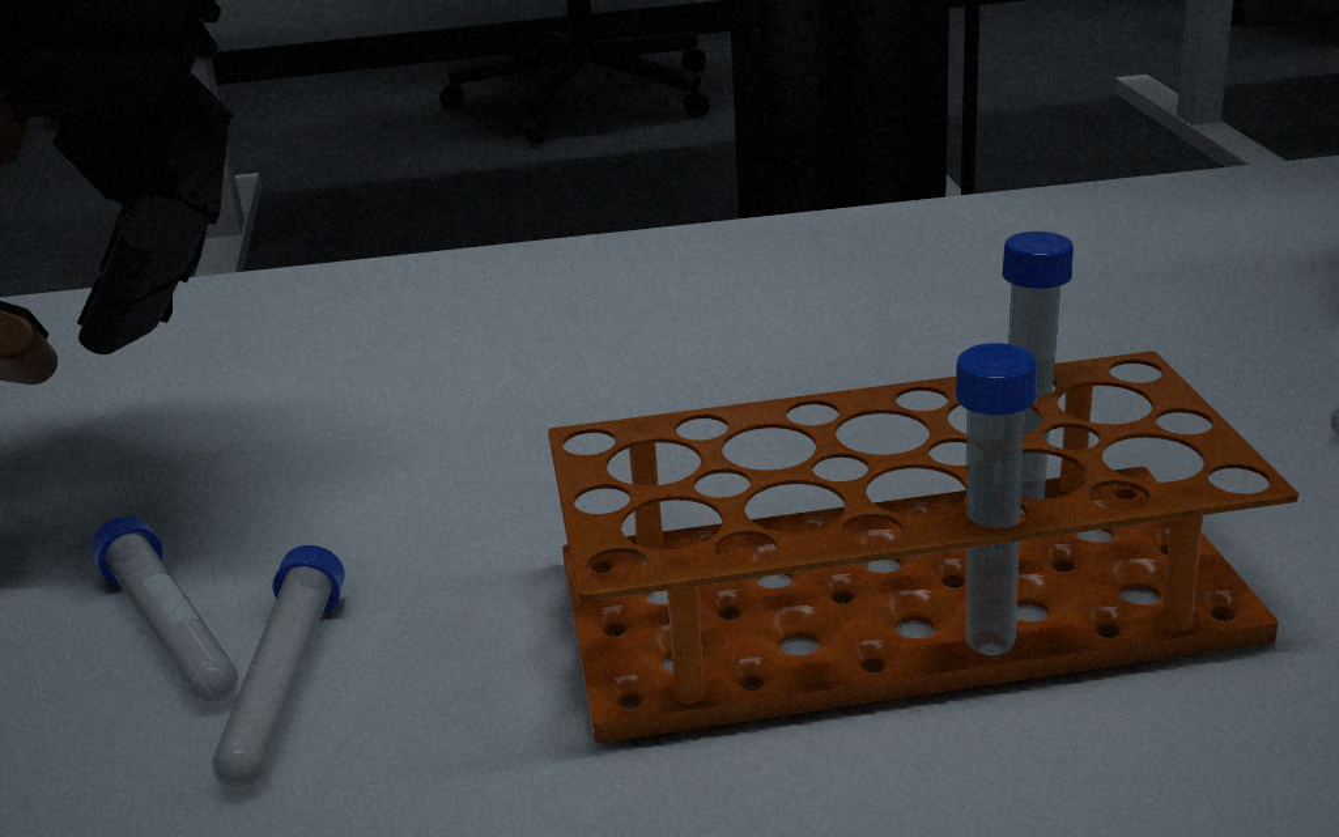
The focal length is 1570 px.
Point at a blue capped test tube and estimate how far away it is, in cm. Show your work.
Pixel: (987, 502)
Edge pixels: (966, 469), (1022, 469)
Apparent size = 1022 - 966 = 56 px
Actual size: about 1.5 cm
Distance from the camera = focal length * actual size / apparent size = 1570 * 1.5 / 56 = 42.1 cm
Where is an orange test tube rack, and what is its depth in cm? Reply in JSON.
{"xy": [841, 539], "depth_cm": 44.5}
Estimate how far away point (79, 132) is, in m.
0.57
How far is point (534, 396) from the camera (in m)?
0.65
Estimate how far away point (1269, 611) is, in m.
0.48
